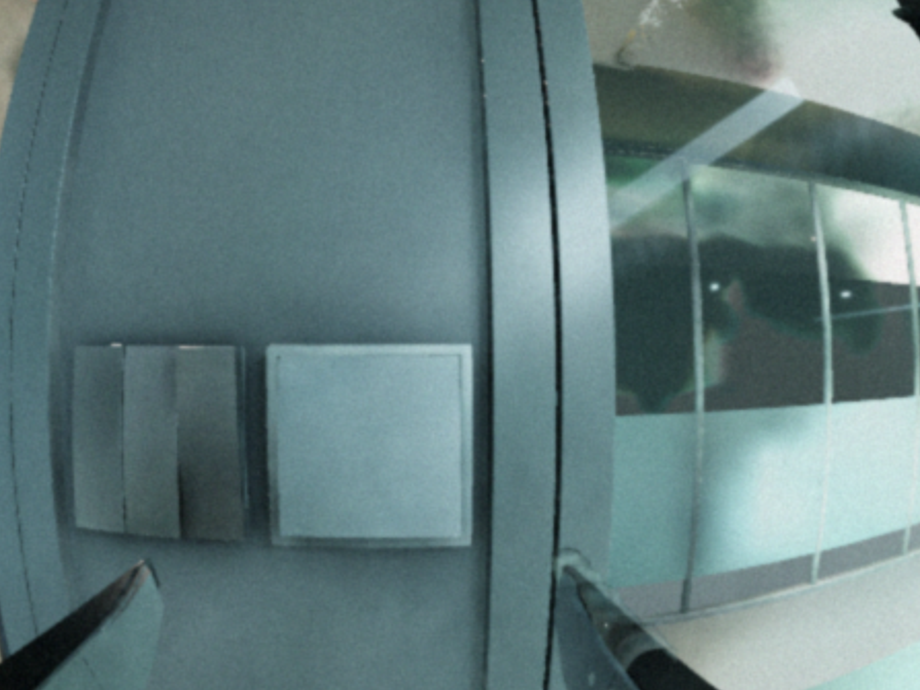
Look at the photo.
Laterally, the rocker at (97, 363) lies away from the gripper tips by 0.130 m left.
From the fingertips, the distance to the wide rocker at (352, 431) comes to 0.119 m.
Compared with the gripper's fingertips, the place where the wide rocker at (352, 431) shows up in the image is higher.
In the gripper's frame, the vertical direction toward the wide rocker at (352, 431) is down.
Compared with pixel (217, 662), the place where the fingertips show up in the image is higher.
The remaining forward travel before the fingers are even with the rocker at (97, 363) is 0.132 m.
